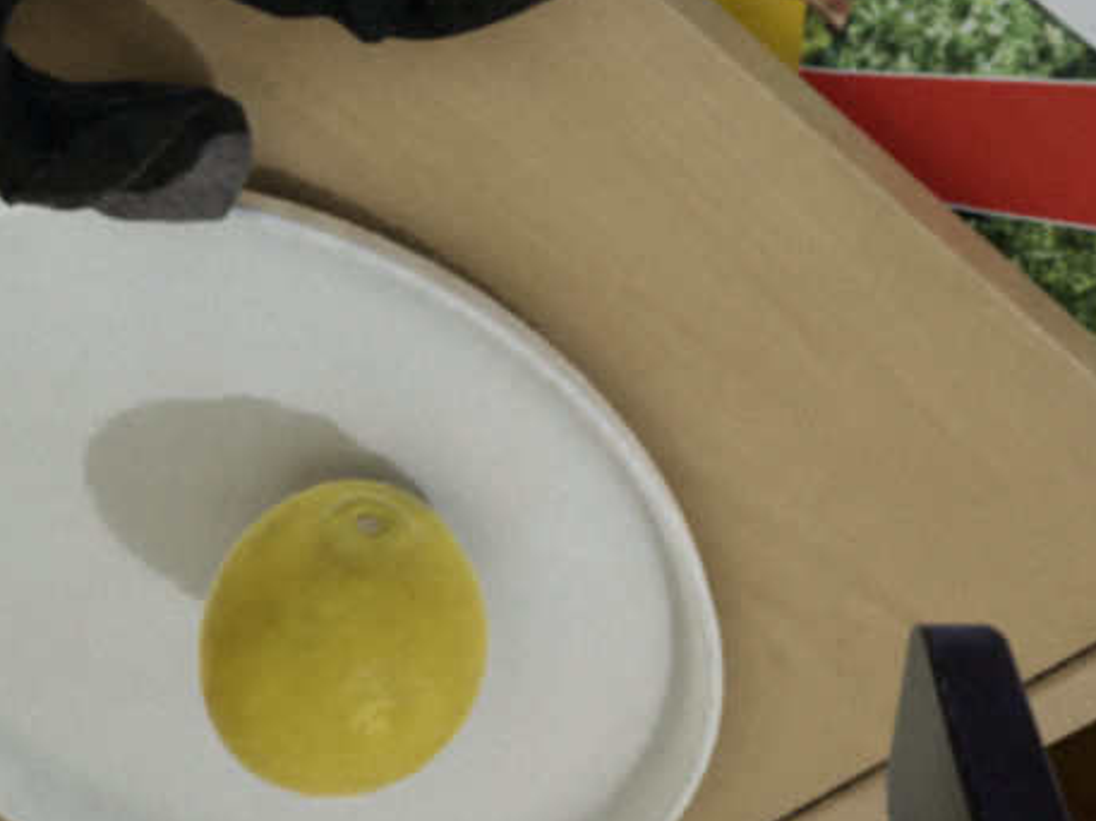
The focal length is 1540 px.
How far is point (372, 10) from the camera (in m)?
0.282
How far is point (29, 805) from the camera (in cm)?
47.6
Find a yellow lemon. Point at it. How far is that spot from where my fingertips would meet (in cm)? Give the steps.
Where the fingertips would meet: pixel (404, 601), depth ≈ 13.3 cm
Yellow lemon: pixel (370, 586), depth ≈ 33.9 cm
Forward = object depth − fingertip depth = 33.9 − 13.3 = 20.6 cm
Right of the fingertips ≈ -2.7 cm
Down from the fingertips ≈ 4.6 cm
Total distance = √(forward² + right² + down²) = √(20.6² + (-2.7)² + 4.6²) = 21.3 cm
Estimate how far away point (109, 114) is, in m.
0.279
